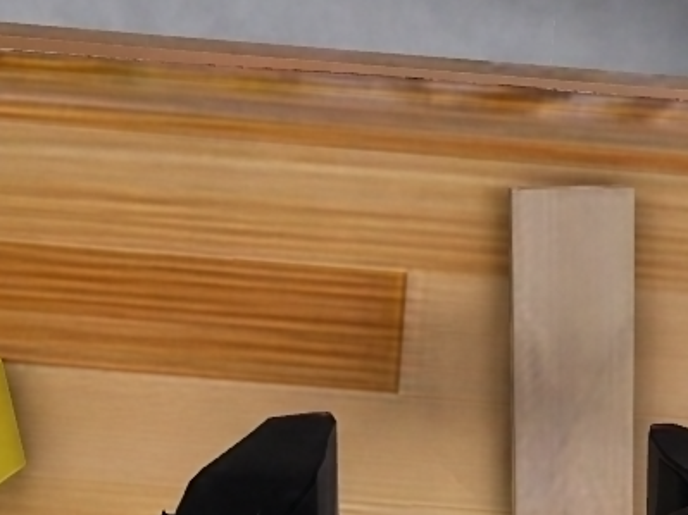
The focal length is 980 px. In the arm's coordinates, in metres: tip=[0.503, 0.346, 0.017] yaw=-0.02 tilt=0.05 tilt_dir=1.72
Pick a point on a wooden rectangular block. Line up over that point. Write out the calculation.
Wooden rectangular block: pixel (554, 503)
Spot straight below the gripper: (478, 372)
Gap right in the image ~ 0.018 m
Gap up in the image ~ -0.030 m
Image right, in the arm's axes = (cos(yaw), sin(yaw)) = (cos(-0.02), sin(-0.02)) = (1.000, -0.020)
Image up, in the arm's axes = (-sin(yaw), cos(yaw)) = (0.020, 1.000)
Move = gap right * image right + gap up * image up = 0.018 * (1.000, -0.020) + (-0.030) * (0.020, 1.000) = (0.017, -0.030) m
Goal = tip + move = (0.503, 0.346) + (0.017, -0.030) = (0.520, 0.316) m
Length of the move = sqrt(0.017**2 + (-0.030)**2) = 0.034 m
Already lined up (within 0.02 m)? 0.034 >= 0.02, so no
